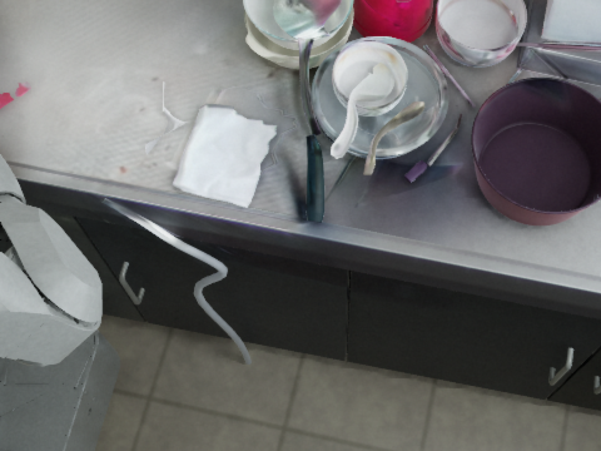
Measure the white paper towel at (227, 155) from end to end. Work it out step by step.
Real span ≈ 11.0 cm
Endpoints: (187, 141), (260, 167)
Span in the image = sqrt((260 - 187)^2 + (167 - 141)^2) = 77 px
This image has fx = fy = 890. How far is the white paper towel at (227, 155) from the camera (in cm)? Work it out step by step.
Distance = focal length * real span / span in the image = 890 * 11.0 / 77 = 127.1 cm
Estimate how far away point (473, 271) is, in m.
1.231
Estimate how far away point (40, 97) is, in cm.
128.4
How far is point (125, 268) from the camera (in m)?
1.533
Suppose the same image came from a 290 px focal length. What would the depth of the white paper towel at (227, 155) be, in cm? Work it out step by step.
Distance = focal length * real span / span in the image = 290 * 11.0 / 77 = 41.4 cm
